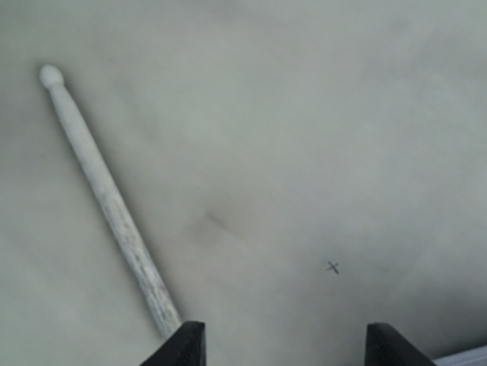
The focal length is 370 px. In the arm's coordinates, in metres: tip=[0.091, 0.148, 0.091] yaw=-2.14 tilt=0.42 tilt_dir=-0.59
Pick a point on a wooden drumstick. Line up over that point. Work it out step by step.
Wooden drumstick: at (110, 208)
Where the gripper would land: (278, 308)
Error right in the picture ≈ -0.109 m
Error up in the picture ≈ 0.062 m
Picture right, in the arm's axes = (cos(yaw), sin(yaw)) = (cos(-2.14), sin(-2.14)) = (-0.539, -0.842)
Picture up, in the arm's axes = (-sin(yaw), cos(yaw)) = (0.842, -0.539)
Move = error right × picture right + error up × picture up = -0.109 × (-0.539, -0.842) + 0.062 × (0.842, -0.539) = (0.111, 0.058) m
Goal = tip + move = (0.091, 0.148) + (0.111, 0.058) = (0.202, 0.206) m
Distance to move = √(0.111² + 0.058²) = 0.125 m
Lined up before moving (within 0.02 m)? 0.125 ≥ 0.02, so no
